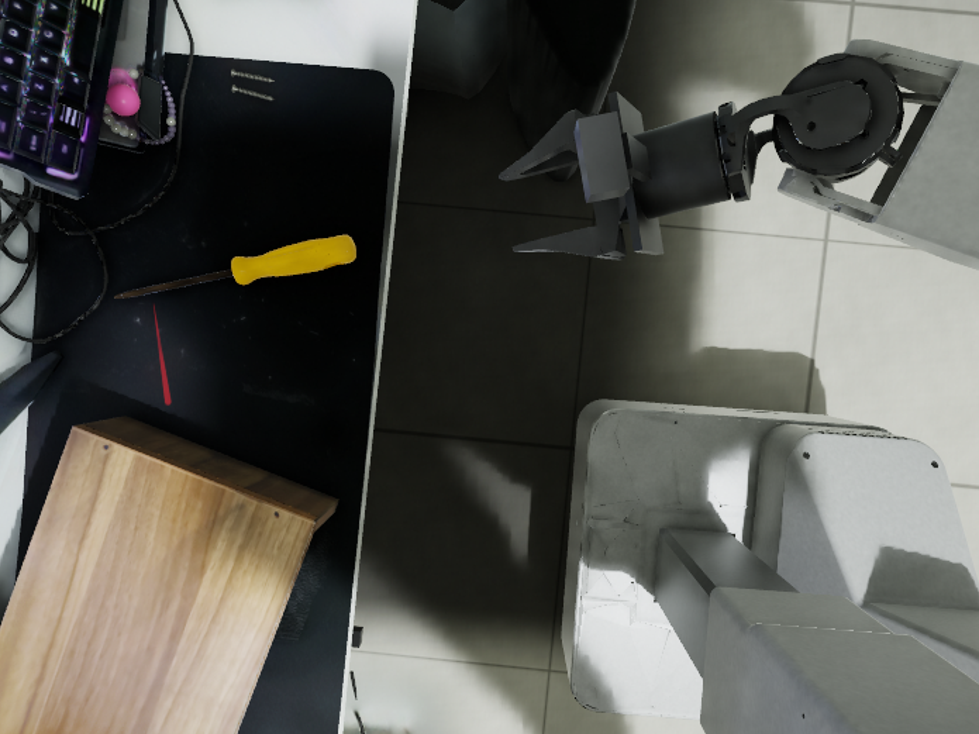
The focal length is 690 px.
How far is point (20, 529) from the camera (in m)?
0.626
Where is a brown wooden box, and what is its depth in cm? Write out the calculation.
Position in the image: (110, 571)
Endpoints: (9, 599), (254, 688)
Size in the image = √((254 - 9)² + (688 - 599)²) = 261 px
True size ≈ 20.9 cm
Depth = focal length × true size / size in the image = 690 × 20.9 / 261 = 55.3 cm
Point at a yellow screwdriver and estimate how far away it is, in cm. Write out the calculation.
Position in the image: (314, 250)
Endpoints: (123, 298), (354, 246)
Size in the image = √((354 - 123)² + (298 - 246)²) = 237 px
True size ≈ 21.1 cm
Depth = focal length × true size / size in the image = 690 × 21.1 / 237 = 61.4 cm
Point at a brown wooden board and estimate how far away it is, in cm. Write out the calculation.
Position in the image: (210, 467)
Endpoints: (95, 421), (330, 515)
Size in the image = √((330 - 95)² + (515 - 421)²) = 253 px
True size ≈ 21.1 cm
Depth = focal length × true size / size in the image = 690 × 21.1 / 253 = 57.5 cm
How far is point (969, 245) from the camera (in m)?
0.368
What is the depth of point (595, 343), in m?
1.347
